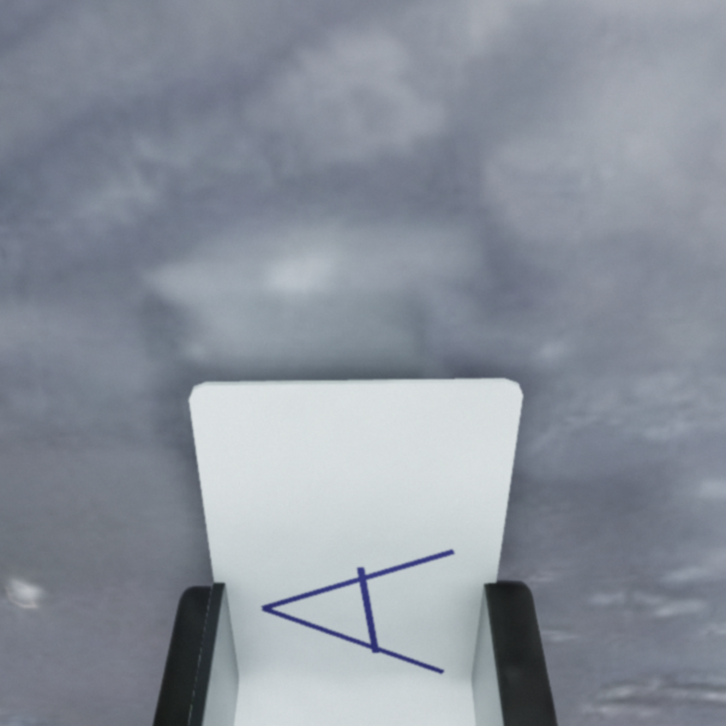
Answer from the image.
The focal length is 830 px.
Give me the range from the camera to point (389, 30). Answer: 8.2 cm
At what distance from the camera does point (373, 18) appear? Answer: 8.2 cm
depth check: point (648, 546) vs point (293, 325), which is farther Answer: point (648, 546)
i need the depth for point (172, 438) Answer: 11.4 cm
Range to point (217, 124)? Answer: 8.7 cm
Depth reading at point (425, 52)? Answer: 8.4 cm
